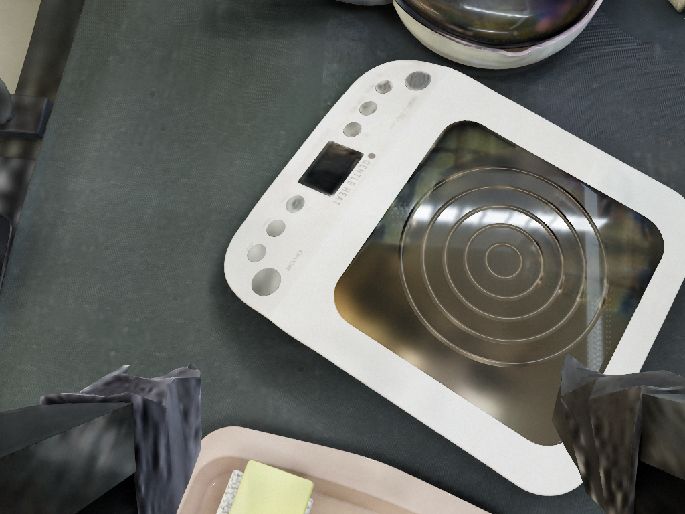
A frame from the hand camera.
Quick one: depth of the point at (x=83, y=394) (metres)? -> Somewhere near 0.093 m.
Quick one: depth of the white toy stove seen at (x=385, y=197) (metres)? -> Somewhere near 0.313 m.
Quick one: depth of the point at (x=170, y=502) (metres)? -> Somewhere near 0.102 m.
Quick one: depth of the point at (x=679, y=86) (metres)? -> Somewhere near 0.375 m.
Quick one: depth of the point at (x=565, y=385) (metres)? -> Somewhere near 0.113 m.
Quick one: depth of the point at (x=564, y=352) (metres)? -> Somewhere near 0.289 m.
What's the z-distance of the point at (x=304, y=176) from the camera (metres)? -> 0.327 m from the camera.
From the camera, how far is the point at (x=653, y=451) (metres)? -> Somewhere near 0.092 m.
